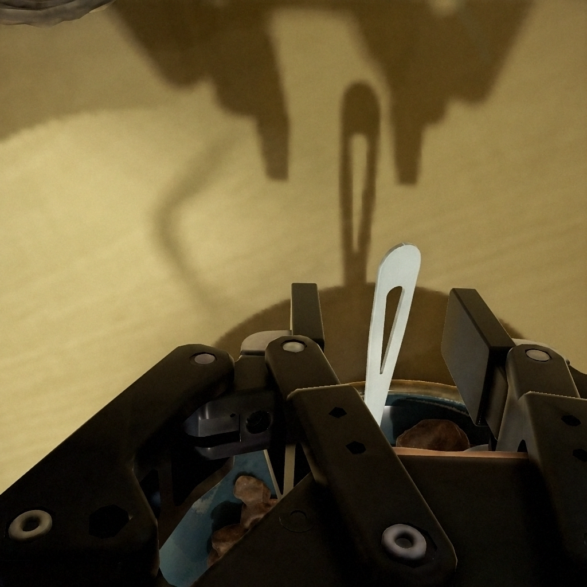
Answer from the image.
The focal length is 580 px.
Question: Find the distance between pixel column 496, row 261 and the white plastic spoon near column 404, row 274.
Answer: Somewhere around 6.9cm.

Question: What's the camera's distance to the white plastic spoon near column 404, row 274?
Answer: 16.5cm or so.

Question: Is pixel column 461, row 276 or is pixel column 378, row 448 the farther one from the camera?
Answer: Pixel column 461, row 276 is more distant.

